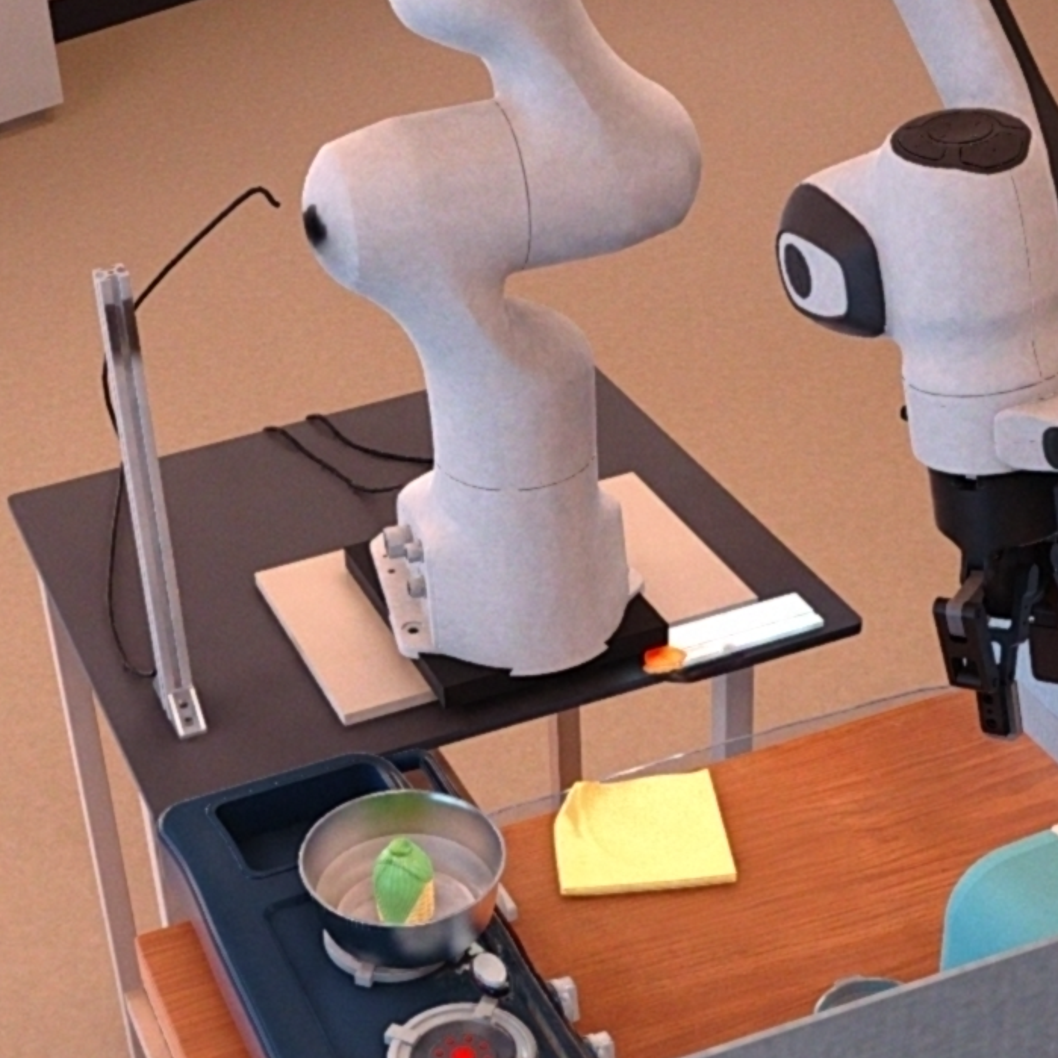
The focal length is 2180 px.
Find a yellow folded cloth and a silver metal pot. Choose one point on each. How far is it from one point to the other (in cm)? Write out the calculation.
Yellow folded cloth: pixel (645, 846), depth ~ 136.4 cm
Silver metal pot: pixel (460, 905), depth ~ 127.2 cm
Gap in the image plane ~ 12.6 cm
Depth gap = 136.4 - 127.2 = 9.2 cm
Distance = sqrt(gap in the image plane**2 + depth gap**2) = sqrt(12.6**2 + 9.2**2) = 15.6 cm
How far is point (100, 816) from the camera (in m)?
1.999
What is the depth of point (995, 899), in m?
1.093
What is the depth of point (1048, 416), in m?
1.121
